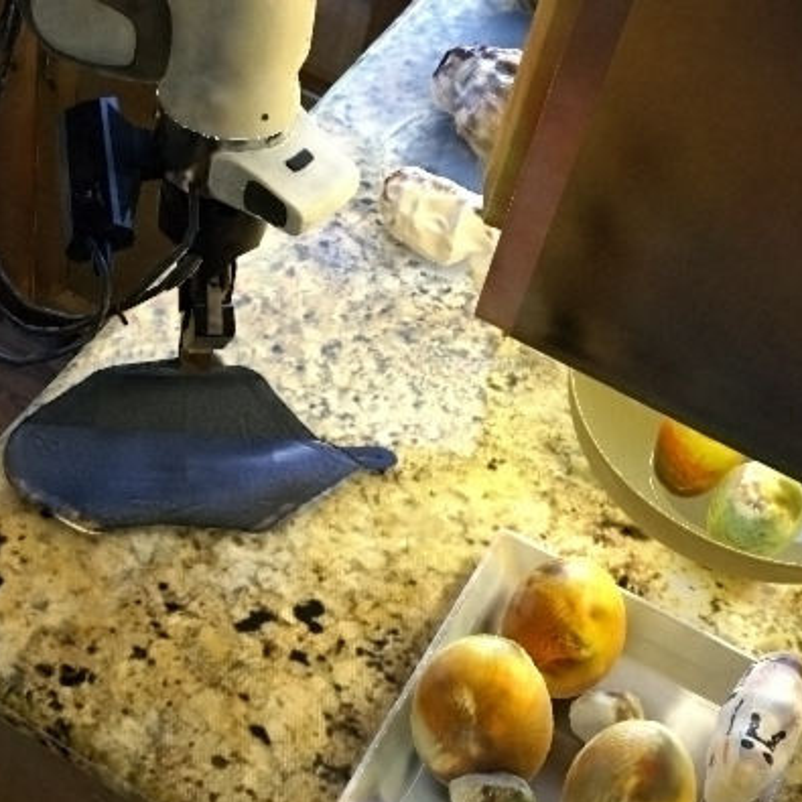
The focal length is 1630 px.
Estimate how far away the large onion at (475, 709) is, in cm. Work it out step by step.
Real span ≈ 8.9 cm
Edges: (412, 713), (552, 706)
Span in the image = √((552 - 412)² + (713 - 706)²) = 140 px
Distance from the camera = focal length · real span / span in the image = 1630 · 8.9 / 140 = 103.6 cm
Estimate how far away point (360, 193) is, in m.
1.43
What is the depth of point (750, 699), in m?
1.03
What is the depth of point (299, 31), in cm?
93.0
